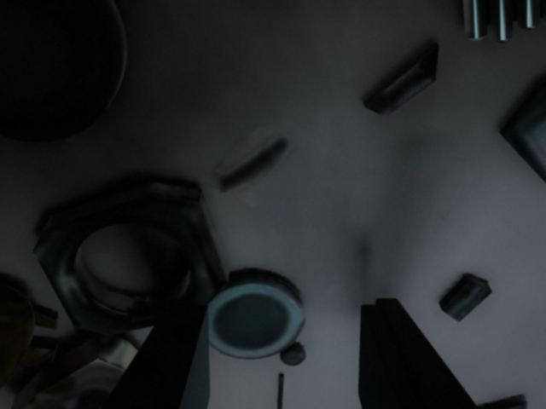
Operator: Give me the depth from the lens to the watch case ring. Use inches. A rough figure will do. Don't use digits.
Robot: five inches
